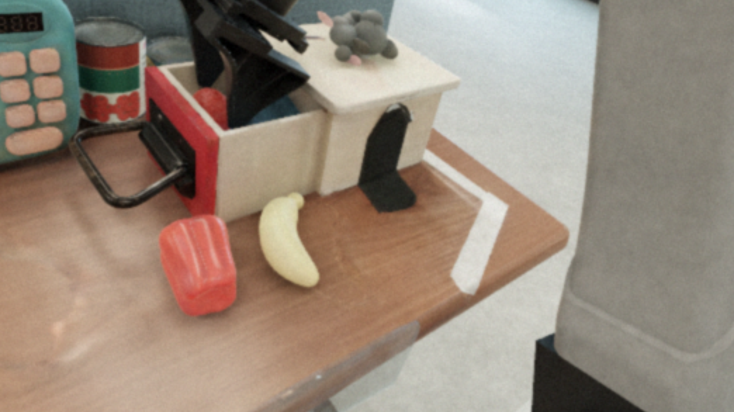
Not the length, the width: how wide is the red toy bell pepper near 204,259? 46 millimetres
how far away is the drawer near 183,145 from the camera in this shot 393 millimetres
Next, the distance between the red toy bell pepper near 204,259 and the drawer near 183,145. 100 millimetres
